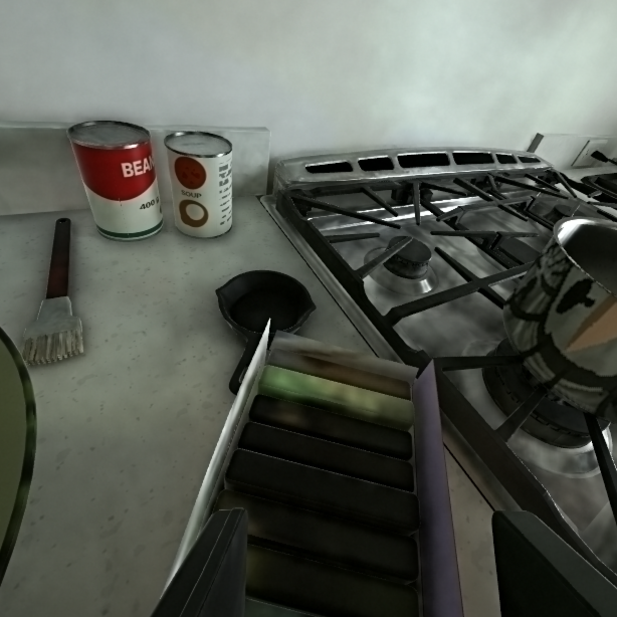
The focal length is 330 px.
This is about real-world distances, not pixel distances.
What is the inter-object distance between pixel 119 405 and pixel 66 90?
0.346 metres

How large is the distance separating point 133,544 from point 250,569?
13.2 cm

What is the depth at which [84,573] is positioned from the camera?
202 mm

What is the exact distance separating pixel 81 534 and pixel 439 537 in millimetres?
207

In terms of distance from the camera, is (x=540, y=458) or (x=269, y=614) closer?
(x=269, y=614)

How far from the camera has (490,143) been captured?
0.731 meters

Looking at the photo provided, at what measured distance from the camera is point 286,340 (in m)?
0.182

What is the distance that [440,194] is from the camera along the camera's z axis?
0.638m

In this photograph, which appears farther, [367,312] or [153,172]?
[153,172]

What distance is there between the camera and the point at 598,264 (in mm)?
325

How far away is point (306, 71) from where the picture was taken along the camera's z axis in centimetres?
44.1

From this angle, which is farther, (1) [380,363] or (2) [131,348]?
(2) [131,348]

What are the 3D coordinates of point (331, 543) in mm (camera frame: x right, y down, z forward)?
(9, 86, 130)

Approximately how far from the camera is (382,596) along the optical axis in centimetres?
12.3

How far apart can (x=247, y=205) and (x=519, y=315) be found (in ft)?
1.292

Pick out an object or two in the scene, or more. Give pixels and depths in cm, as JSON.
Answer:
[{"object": "dark packet", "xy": [287, 414], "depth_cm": 16.2}, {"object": "steel pot", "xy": [614, 290], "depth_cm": 33.0}, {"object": "red label can", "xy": [121, 161], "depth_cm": 33.2}, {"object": "white can", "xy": [188, 173], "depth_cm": 36.1}]

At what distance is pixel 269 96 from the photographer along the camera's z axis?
1.456 ft

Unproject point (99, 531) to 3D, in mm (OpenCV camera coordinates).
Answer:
(-124, 131, 215)
